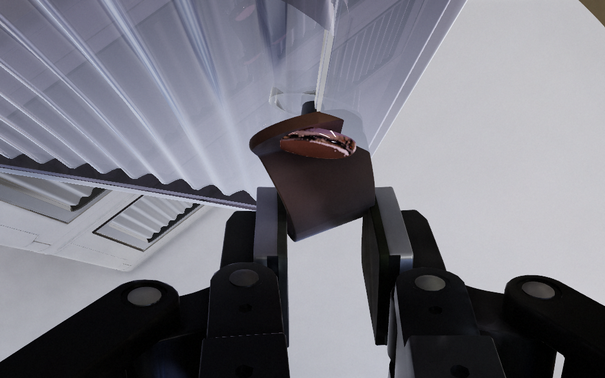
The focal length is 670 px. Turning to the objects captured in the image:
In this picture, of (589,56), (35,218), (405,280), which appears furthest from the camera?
(589,56)

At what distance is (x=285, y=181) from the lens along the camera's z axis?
13.1 cm

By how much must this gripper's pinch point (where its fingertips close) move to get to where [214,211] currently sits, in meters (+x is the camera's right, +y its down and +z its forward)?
(-0.116, 0.021, 0.676)

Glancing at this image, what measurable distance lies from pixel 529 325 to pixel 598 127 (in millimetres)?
836

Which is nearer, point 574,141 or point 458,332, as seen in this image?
point 458,332

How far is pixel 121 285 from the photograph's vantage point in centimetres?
11.6

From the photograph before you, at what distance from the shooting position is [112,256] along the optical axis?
70.4 cm

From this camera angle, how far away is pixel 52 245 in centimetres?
53.9

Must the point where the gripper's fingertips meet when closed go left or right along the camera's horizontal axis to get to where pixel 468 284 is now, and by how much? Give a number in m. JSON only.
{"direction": "right", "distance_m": 0.198}

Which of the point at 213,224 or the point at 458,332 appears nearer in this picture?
the point at 458,332

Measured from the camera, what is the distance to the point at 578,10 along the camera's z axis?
2.932 feet

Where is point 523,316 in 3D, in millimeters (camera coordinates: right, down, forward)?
(37, 21, 112)

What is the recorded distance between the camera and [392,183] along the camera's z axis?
33.46 inches

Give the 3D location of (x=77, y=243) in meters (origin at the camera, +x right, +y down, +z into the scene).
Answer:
(-0.194, 0.047, 0.581)

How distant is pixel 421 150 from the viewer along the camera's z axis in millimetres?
858

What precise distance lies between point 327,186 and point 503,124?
2.548 ft

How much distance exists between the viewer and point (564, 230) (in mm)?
842

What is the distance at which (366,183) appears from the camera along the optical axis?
0.139 metres

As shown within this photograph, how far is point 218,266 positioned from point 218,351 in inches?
29.24

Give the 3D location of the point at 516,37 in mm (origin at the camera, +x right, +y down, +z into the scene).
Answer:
(281, -199, 886)

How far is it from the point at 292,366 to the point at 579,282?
36.8 centimetres

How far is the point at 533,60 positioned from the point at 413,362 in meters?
0.859

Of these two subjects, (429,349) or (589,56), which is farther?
(589,56)

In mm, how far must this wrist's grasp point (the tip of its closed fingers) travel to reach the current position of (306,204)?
28

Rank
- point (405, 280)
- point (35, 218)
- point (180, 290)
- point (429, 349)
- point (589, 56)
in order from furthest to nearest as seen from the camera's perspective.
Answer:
point (589, 56) → point (180, 290) → point (35, 218) → point (405, 280) → point (429, 349)

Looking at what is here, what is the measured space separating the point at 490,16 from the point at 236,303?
33.67 inches

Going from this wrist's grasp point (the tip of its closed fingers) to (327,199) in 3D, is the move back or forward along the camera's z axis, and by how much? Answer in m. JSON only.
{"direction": "back", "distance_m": 0.026}
